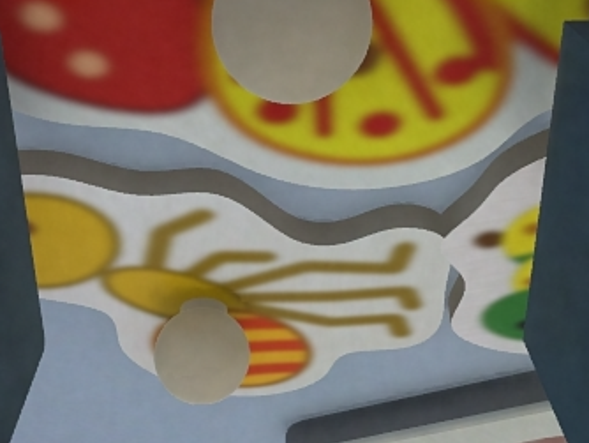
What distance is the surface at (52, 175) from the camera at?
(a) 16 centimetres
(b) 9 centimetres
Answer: b
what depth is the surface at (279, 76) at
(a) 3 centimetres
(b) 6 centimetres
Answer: b
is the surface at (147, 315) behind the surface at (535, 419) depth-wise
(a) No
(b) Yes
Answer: a
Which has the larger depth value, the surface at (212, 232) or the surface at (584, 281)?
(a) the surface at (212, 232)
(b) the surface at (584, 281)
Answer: a
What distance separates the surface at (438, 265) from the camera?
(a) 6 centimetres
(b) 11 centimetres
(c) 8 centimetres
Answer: b
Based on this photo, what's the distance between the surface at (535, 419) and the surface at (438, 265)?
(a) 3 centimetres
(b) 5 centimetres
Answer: b
